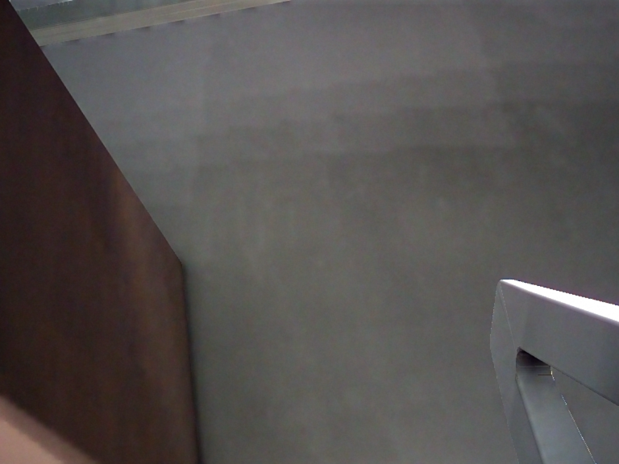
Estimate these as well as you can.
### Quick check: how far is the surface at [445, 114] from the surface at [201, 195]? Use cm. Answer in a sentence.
As the crow flies, the surface at [445, 114] to the surface at [201, 195] is 38.9 cm.

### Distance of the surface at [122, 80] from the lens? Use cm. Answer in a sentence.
From the viewpoint of this photo, the surface at [122, 80] is 110.5 cm away.

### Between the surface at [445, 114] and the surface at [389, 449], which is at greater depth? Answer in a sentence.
Seen from the camera, of the surface at [445, 114] and the surface at [389, 449] the further one is the surface at [445, 114].

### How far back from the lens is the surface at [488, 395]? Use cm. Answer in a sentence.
The z-distance from the camera to the surface at [488, 395] is 80.9 cm.

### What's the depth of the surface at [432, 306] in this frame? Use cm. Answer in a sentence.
The surface at [432, 306] has a depth from the camera of 86.8 cm.

